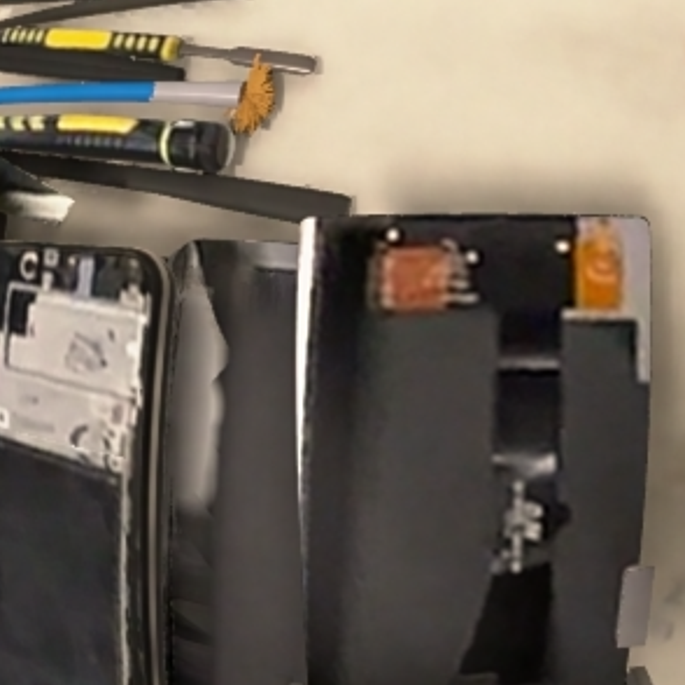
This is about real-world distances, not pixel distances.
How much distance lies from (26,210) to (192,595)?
110 mm

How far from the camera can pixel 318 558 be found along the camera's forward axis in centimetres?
11.5

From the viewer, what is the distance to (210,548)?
0.150 metres

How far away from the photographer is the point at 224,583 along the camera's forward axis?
0.150 metres

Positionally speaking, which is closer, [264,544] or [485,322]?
[485,322]

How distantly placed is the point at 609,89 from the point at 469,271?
78 millimetres

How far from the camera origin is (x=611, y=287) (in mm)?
102

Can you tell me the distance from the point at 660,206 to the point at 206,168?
117mm

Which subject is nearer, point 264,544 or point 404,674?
point 404,674

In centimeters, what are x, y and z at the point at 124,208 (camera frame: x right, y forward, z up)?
(-6.4, 17.2, 3.9)

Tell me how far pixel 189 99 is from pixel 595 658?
168mm

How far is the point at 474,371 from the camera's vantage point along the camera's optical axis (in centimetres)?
10.8

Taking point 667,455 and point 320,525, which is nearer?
point 320,525

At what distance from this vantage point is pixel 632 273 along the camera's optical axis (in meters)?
0.101

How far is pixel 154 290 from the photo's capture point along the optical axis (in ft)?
0.401

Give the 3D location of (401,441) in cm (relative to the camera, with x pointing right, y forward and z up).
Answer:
(1.1, 11.1, -1.8)

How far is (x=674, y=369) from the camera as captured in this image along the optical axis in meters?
0.140

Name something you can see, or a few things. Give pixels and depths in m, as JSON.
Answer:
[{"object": "black phone screen", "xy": [532, 488], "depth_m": 0.106}]
